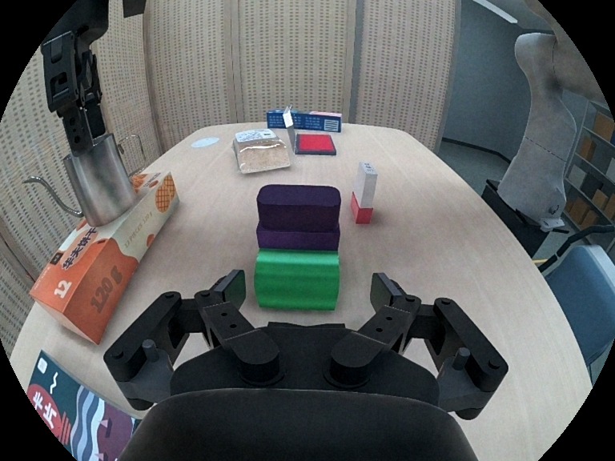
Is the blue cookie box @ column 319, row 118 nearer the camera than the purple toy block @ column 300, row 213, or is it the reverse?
the purple toy block
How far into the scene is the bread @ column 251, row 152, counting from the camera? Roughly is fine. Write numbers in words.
thirty-four centimetres
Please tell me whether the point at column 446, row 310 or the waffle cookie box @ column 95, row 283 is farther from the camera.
the waffle cookie box @ column 95, row 283
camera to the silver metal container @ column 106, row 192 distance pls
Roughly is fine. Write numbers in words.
sixteen centimetres
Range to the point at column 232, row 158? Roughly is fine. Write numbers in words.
forty-one centimetres
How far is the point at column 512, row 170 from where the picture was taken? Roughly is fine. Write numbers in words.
thirty-two centimetres
